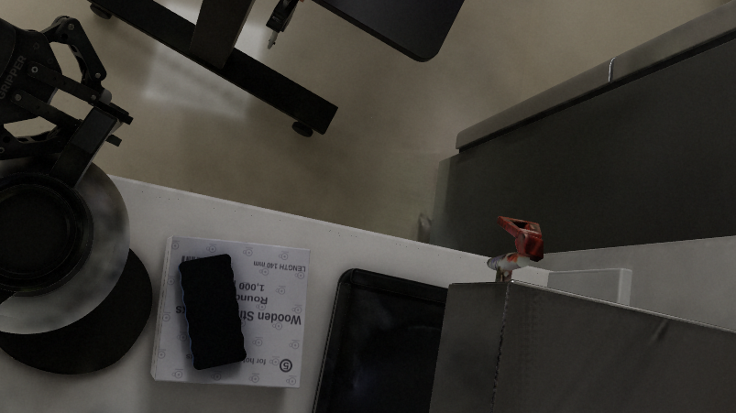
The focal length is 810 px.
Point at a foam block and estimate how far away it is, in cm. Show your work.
Location: (203, 307)
Edges: (203, 257), (220, 365)
Size in the image = √((220 − 203)² + (365 − 257)²) = 109 px
Actual size ≈ 10.5 cm
Depth = focal length × actual size ÷ size in the image = 810 × 10.5 ÷ 109 = 78.0 cm
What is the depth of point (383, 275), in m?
0.924
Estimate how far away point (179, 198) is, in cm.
90.6
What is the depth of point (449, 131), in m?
1.946
